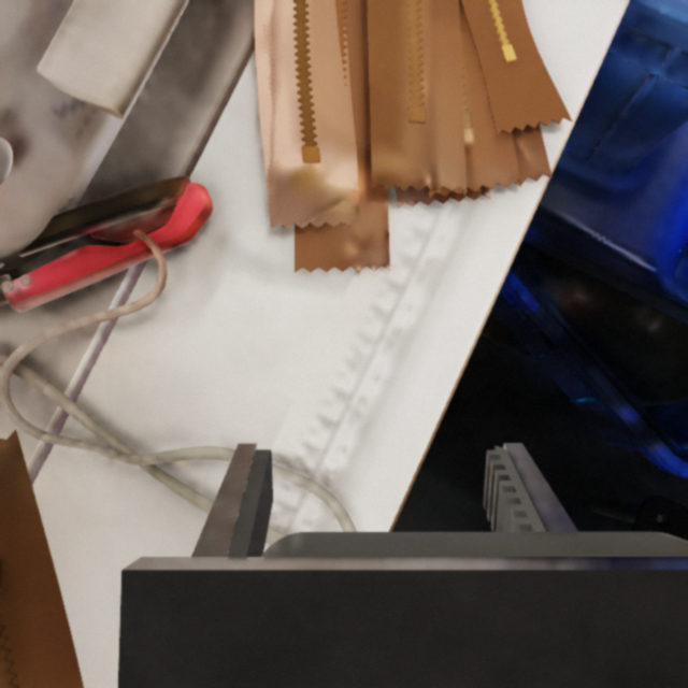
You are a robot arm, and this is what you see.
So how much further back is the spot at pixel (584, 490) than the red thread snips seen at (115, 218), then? 734 millimeters
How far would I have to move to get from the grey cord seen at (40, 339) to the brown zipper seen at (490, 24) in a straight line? 180 millimeters
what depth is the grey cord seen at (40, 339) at 227 millimeters
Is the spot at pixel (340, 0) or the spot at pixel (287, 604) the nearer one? The spot at pixel (287, 604)
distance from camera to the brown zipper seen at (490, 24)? 237 millimeters
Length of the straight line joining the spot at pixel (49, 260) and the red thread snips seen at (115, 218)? 28 millimeters
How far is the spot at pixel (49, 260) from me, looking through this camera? 238 millimeters
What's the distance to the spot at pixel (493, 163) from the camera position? 232 millimeters
